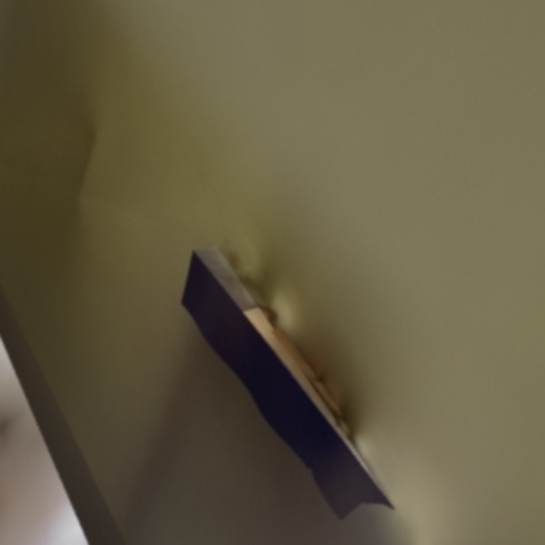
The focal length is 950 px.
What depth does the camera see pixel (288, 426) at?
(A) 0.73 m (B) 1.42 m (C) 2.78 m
B
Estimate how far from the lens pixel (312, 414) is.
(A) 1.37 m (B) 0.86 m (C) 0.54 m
A
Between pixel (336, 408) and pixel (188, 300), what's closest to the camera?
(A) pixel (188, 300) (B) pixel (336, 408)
B
